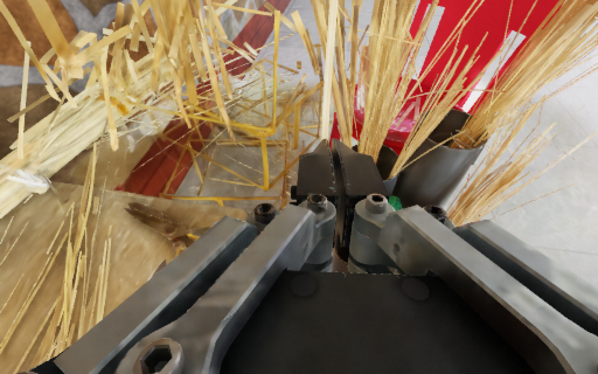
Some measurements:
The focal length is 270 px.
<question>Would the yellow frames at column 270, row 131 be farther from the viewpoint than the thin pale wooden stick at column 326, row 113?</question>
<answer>Yes.</answer>
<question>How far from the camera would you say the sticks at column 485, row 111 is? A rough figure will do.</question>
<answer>About 16 inches.</answer>
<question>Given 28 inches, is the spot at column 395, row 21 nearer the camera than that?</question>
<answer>Yes.</answer>
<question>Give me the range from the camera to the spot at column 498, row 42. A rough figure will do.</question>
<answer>About 24 inches.</answer>
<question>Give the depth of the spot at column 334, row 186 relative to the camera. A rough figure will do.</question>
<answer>About 3 inches.</answer>
